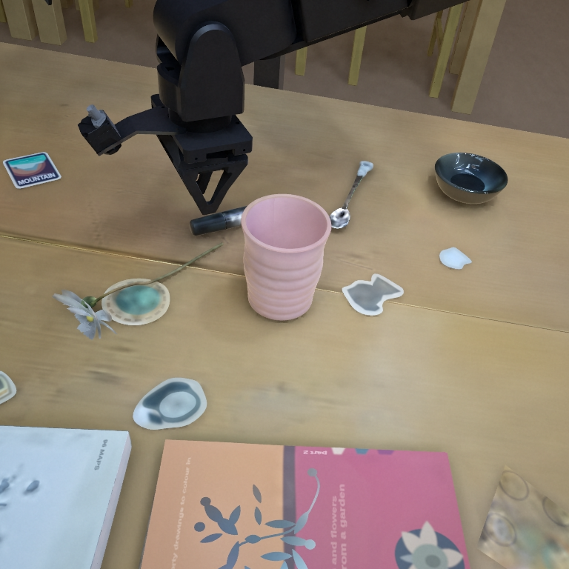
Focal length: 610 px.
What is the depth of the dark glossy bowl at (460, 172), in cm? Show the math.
Physical size ≈ 9.2 cm
Edge pixels: (436, 178), (508, 178)
Apparent size = 508 - 436 = 72 px
Distance from the camera = focal length · physical size / apparent size = 610 · 9.2 / 72 = 77.9 cm
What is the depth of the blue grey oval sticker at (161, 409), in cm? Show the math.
Physical size ≈ 6.0 cm
Edge pixels: (135, 423), (202, 389)
Apparent size = √((202 - 135)² + (423 - 389)²) = 75 px
Distance from the camera = focal length · physical size / apparent size = 610 · 6.0 / 75 = 48.8 cm
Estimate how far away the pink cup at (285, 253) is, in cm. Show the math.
Physical size ≈ 12.0 cm
Edge pixels: (285, 194), (285, 319)
Apparent size = 319 - 194 = 125 px
Distance from the camera = focal length · physical size / apparent size = 610 · 12.0 / 125 = 58.6 cm
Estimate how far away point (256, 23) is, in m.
0.501
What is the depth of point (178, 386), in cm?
52.6
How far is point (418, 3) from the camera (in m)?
0.543
